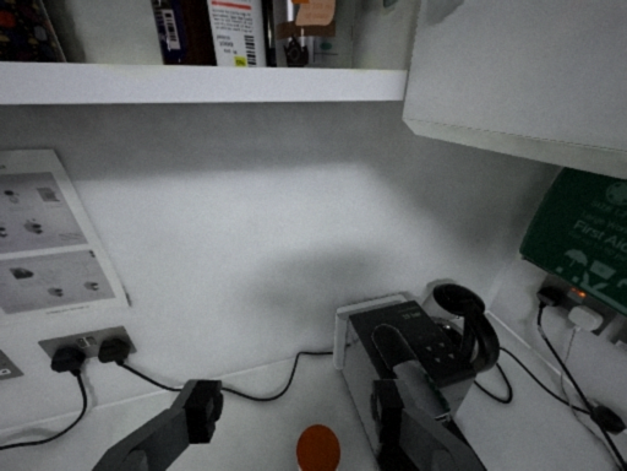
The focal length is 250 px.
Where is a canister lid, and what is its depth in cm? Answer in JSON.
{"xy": [312, 454], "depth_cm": 42.7}
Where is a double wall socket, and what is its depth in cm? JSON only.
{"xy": [92, 350], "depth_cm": 52.4}
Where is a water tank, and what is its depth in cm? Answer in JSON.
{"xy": [339, 329], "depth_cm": 59.1}
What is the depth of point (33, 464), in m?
0.517
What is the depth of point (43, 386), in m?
0.540
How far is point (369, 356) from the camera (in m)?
0.471
